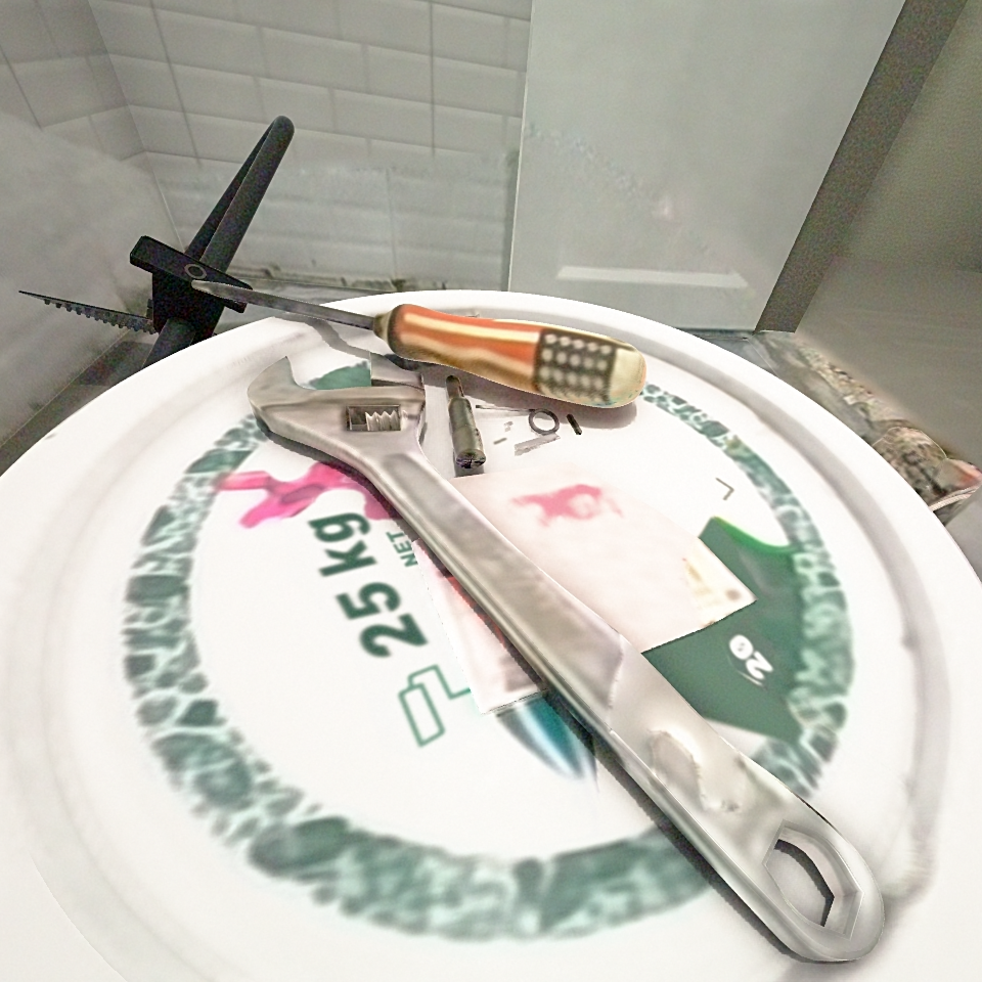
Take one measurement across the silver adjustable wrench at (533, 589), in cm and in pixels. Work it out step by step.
True size ≈ 21.1 cm
Edges: (332, 389), (880, 934)
Apparent size = √((880 - 332)² + (934 - 389)²) = 773 px
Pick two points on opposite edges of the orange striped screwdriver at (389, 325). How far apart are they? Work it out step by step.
True size ≈ 20.6 cm
Edges: (191, 283), (645, 381)
Apparent size = √((645 - 191)² + (381 - 283)²) = 464 px
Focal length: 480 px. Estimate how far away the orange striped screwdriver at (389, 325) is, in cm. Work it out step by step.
Depth = focal length × true size / apparent size = 480 × 20.6 / 464 = 21.3 cm
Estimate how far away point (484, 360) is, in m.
0.209
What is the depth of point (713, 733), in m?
0.112
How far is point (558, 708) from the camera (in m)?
0.129
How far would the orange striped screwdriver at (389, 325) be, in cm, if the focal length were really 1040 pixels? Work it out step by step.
Depth = focal length × true size / apparent size = 1040 × 20.6 / 464 = 46.2 cm
